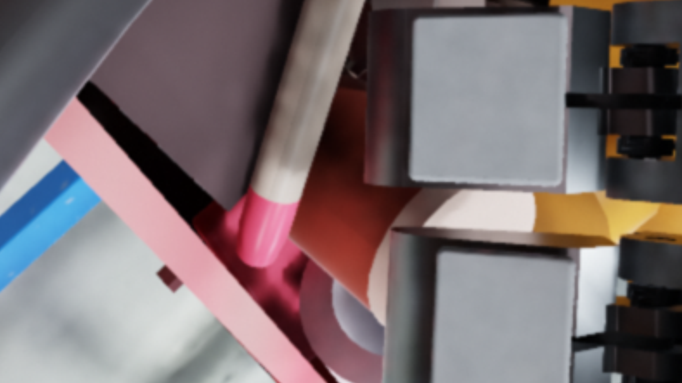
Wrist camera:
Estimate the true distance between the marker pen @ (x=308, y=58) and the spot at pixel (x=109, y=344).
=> A straight line from the marker pen @ (x=308, y=58) to the spot at pixel (x=109, y=344) would be 1.097 metres long.
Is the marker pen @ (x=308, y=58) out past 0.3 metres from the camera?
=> No.
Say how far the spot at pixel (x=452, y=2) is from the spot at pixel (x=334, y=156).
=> Measured in 3D, the distance from the spot at pixel (x=452, y=2) to the spot at pixel (x=334, y=156) is 0.042 metres.
